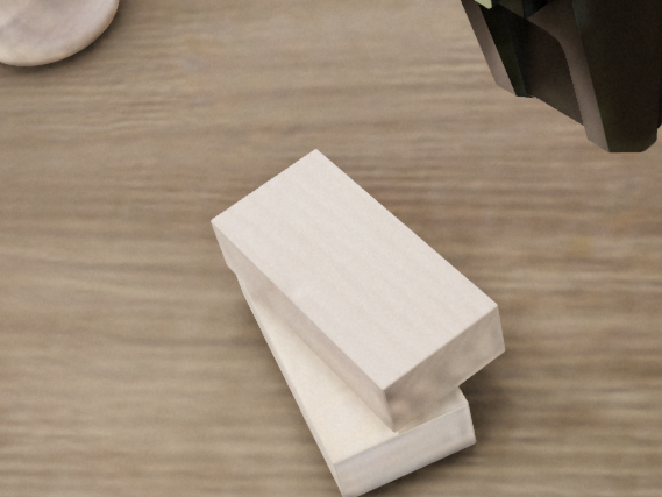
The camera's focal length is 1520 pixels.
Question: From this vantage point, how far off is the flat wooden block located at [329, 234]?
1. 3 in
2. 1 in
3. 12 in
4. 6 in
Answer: 3. 12 in

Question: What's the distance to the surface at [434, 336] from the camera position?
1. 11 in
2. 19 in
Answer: 1. 11 in

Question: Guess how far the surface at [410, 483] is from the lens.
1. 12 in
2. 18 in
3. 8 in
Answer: 1. 12 in

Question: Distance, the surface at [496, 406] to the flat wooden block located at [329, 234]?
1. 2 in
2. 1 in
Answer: 1. 2 in

